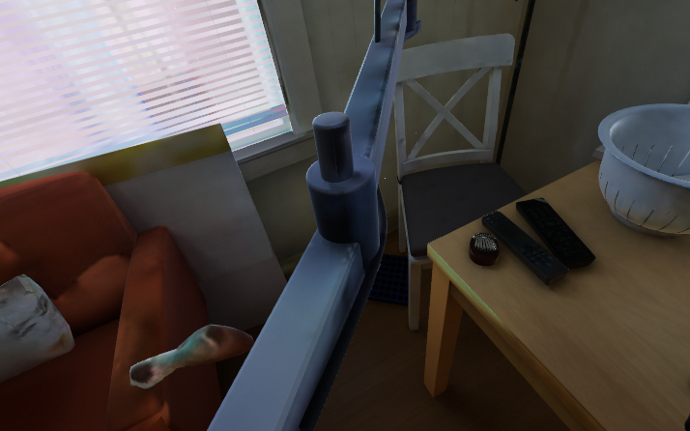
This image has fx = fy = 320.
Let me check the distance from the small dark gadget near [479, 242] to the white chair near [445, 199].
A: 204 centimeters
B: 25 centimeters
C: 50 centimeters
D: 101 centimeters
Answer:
C
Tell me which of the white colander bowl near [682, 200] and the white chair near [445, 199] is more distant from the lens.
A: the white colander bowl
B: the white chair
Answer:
B
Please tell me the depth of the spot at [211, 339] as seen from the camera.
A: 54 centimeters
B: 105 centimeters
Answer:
A
